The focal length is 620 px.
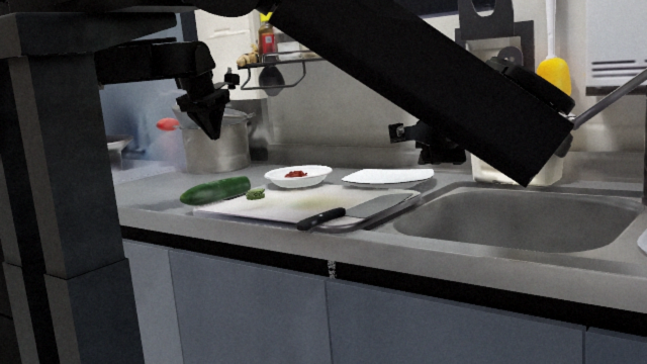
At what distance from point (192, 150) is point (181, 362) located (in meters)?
0.577

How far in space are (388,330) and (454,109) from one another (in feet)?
1.455

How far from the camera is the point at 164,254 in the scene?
127.3 cm

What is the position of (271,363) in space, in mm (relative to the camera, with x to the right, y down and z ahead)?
(-96, 333, 1138)

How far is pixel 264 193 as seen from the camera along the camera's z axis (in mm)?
1251

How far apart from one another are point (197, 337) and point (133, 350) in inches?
22.50

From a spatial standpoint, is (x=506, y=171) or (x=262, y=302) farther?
(x=262, y=302)

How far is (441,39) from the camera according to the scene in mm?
605

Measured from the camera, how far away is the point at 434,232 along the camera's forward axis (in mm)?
1185

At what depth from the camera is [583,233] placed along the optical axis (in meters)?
1.146

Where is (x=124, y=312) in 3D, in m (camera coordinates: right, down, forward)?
(-0.222, 0.146, 0.693)

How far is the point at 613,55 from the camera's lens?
1.127 meters

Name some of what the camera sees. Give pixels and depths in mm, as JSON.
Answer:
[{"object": "black handled kitchen knife", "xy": [381, 204], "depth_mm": 1097}, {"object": "spice rack", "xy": [275, 84], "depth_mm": 1558}, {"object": "green cucumber", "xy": [216, 188], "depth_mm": 1233}, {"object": "steel pot", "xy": [236, 147], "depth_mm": 1659}, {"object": "white square plate", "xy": [397, 178], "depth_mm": 1355}]

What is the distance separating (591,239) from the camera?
3.741 ft

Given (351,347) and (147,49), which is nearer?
(351,347)

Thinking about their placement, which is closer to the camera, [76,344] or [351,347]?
[76,344]

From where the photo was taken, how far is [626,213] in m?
1.085

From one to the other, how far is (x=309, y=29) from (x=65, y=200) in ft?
0.992
